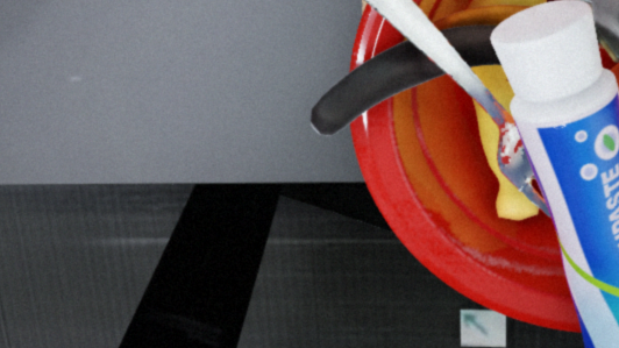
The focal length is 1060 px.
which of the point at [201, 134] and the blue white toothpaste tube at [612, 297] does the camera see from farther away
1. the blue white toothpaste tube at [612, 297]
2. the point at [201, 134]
2. the point at [201, 134]
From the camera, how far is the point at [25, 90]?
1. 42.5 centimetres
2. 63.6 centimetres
1. 42.5 centimetres
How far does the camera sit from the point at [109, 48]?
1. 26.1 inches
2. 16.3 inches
2. 16.3 inches
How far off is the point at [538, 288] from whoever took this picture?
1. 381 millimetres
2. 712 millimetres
1. 381 millimetres
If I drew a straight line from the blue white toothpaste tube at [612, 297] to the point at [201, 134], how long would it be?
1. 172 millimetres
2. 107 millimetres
1. 172 millimetres
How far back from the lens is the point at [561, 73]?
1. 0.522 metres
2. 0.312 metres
2. 0.312 metres
